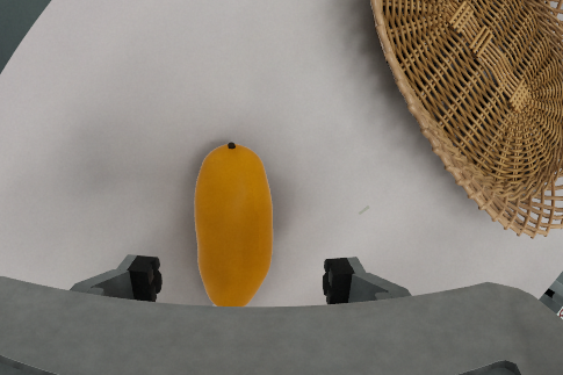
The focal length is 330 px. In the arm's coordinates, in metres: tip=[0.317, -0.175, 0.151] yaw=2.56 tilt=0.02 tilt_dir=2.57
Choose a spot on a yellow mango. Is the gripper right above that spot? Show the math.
Yellow mango: pixel (226, 242)
Spot straight below the gripper: (243, 224)
Offset right in the image ≈ -0.011 m
Offset up in the image ≈ -0.012 m
Image right, in the arm's axes = (cos(yaw), sin(yaw)) = (cos(2.56), sin(2.56)) = (-0.836, 0.549)
Image up, in the arm's axes = (-sin(yaw), cos(yaw)) = (-0.549, -0.836)
Move = offset right × image right + offset up × image up = -0.011 × (-0.836, 0.549) + (-0.012) × (-0.549, -0.836) = (0.016, 0.004) m
New position = tip + move = (0.317, -0.175) + (0.016, 0.004) = (0.333, -0.171) m
Distance to move = √(0.016² + 0.004²) = 0.016 m
Lined up (within 0.02 m)? 0.016 < 0.02, so yes
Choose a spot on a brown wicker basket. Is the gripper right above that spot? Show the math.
Brown wicker basket: pixel (548, 114)
Spot straight below the gripper: (243, 224)
Offset right in the image ≈ 0.291 m
Offset up in the image ≈ 0.076 m
Image right, in the arm's axes = (cos(yaw), sin(yaw)) = (cos(2.56), sin(2.56)) = (-0.836, 0.549)
Image up, in the arm's axes = (-sin(yaw), cos(yaw)) = (-0.549, -0.836)
Move = offset right × image right + offset up × image up = 0.291 × (-0.836, 0.549) + 0.076 × (-0.549, -0.836) = (-0.285, 0.096) m
New position = tip + move = (0.317, -0.175) + (-0.285, 0.096) = (0.032, -0.079) m
Distance to move = √((-0.285)² + 0.096²) = 0.301 m
Lined up (within 0.02 m)? 0.301 ≥ 0.02, so no
